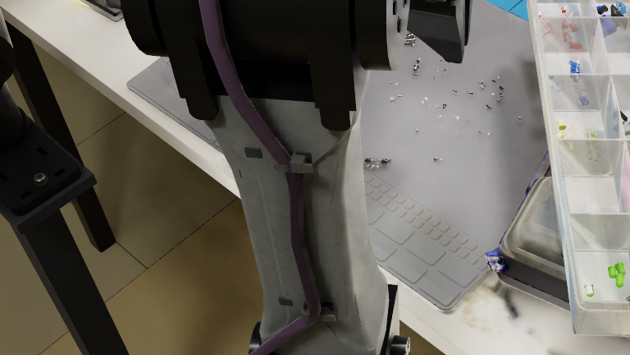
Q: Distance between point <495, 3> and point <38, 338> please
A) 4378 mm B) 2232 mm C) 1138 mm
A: C)
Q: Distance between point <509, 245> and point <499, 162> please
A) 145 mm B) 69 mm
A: A)
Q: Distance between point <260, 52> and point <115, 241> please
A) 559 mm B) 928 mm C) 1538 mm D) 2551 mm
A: C)
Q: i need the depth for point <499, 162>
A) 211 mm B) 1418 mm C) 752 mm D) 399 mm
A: C)
